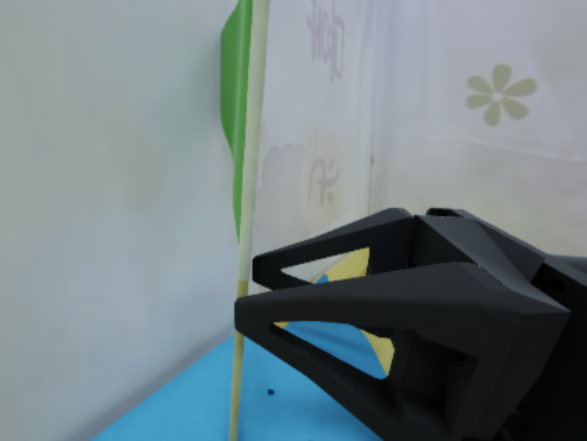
<question>how far the green flag at column 241, row 112 from the spot at pixel column 244, row 433
Give it in meters.</question>
<answer>0.207 meters</answer>
<question>Please report the distance between the lens and the spot at pixel column 474, row 353. Give it in meters.</question>
<answer>0.077 meters</answer>
<question>Can you tell how far the green flag at column 241, row 112 is from the camera, in meters?</question>
<answer>0.120 meters</answer>
<question>What's the z-distance of the spot at pixel column 478, row 289 from the camera, in meters?</question>
<answer>0.077 meters</answer>
<question>I want the one farther from the camera, the spot at pixel column 409, row 417 or the spot at pixel column 244, row 433.</question>
<answer>the spot at pixel column 244, row 433</answer>
